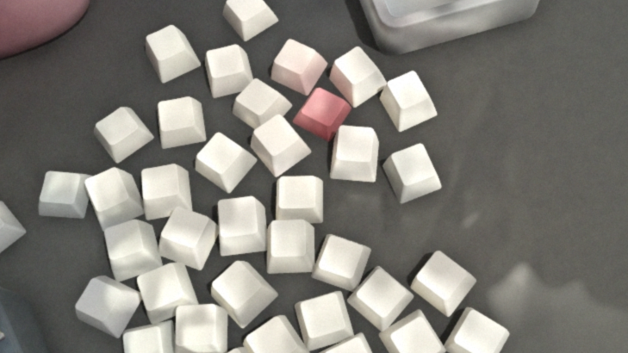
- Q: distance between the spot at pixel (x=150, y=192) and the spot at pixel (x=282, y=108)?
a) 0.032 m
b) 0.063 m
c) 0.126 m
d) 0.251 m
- b
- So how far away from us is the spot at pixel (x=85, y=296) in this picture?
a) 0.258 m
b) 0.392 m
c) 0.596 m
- a
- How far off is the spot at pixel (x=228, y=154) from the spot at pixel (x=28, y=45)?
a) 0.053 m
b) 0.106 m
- b
